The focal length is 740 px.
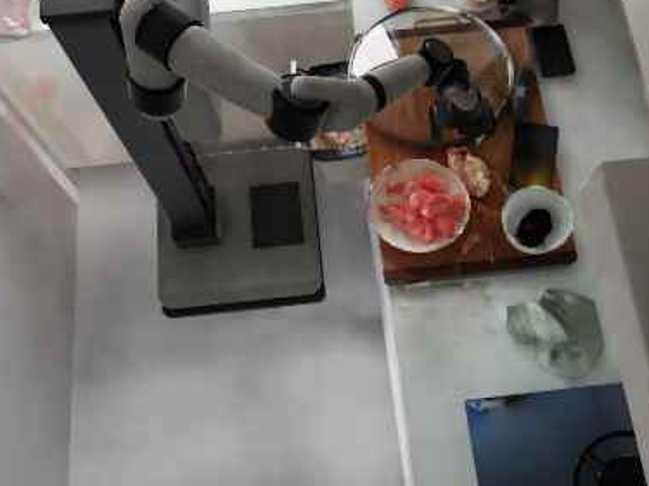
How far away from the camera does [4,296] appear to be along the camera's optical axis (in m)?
1.868

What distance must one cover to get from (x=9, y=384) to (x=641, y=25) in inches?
64.91

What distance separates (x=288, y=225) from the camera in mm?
2178

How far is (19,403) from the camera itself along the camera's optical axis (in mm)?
1895

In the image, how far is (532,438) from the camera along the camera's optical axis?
133.3cm

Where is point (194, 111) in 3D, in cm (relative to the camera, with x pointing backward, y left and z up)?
(-147.1, 25.5, 26.0)

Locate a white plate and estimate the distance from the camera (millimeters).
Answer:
(456, 185), 1467 millimeters

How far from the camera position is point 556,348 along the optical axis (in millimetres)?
1385

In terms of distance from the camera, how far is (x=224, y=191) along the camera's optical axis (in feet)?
7.334

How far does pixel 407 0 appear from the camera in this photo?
167.8 centimetres

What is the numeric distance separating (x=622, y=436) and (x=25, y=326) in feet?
4.843

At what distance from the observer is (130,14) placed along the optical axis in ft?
3.590

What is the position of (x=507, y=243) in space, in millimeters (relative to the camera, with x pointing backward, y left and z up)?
(-1445, -360, 0)

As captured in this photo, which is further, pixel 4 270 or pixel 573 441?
pixel 4 270

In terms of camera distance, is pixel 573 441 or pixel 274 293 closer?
pixel 573 441

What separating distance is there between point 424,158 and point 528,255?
28.8 cm

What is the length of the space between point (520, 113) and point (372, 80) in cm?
50.3
